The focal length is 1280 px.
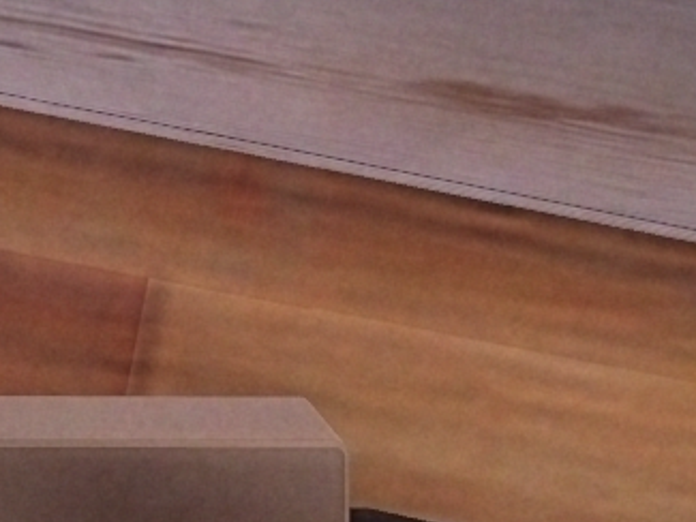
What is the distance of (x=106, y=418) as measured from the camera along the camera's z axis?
0.084 metres

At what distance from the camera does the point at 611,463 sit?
0.573 ft

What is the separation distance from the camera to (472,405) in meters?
0.173

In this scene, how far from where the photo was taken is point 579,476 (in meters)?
0.174

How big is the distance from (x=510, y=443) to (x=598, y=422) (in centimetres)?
1.2

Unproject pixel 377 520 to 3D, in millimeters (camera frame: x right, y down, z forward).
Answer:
(2, 17, 86)

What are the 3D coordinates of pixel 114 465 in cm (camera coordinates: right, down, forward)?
(-1.3, 1.2, 7.2)

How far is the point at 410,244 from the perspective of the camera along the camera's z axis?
172mm

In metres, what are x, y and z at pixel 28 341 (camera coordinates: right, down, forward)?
(-0.042, 0.011, 0.167)

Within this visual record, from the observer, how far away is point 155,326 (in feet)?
0.554

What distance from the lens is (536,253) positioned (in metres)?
0.174

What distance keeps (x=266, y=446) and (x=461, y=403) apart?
0.102m

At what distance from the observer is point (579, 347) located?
17.4 cm

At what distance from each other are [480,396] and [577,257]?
0.074 ft

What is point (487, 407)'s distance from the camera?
0.568ft
